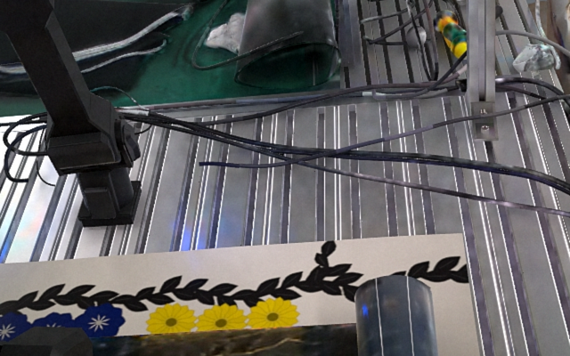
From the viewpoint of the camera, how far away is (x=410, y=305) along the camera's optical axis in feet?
2.952

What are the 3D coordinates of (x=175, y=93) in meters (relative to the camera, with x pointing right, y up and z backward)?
(-0.158, 0.122, -1.430)

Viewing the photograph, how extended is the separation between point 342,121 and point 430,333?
1.403ft

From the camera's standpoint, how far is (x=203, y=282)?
104.9 cm

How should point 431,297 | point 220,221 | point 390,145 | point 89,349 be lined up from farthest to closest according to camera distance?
point 390,145, point 220,221, point 431,297, point 89,349

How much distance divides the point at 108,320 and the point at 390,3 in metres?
0.776

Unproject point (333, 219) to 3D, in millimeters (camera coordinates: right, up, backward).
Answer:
(54, -46, -1105)

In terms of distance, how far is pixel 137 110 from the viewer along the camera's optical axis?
4.268 ft

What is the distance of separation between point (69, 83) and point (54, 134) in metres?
0.086

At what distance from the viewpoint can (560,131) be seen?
1.180 meters

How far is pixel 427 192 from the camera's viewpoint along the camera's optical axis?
3.731 ft

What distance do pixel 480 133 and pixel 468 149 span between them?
3.1cm

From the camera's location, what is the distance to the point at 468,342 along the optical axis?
0.939 metres

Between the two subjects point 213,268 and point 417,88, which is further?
point 417,88

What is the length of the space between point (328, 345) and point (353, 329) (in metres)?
0.031

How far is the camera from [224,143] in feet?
4.144

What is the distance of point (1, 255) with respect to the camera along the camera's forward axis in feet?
3.731

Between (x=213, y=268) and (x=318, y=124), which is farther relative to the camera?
(x=318, y=124)

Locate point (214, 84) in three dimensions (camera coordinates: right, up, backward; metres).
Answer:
(-0.102, 0.134, -1.435)

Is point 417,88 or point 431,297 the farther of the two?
point 417,88

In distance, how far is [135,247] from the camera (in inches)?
43.63

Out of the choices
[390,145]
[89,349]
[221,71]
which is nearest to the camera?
[89,349]

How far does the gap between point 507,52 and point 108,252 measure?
25.45 inches
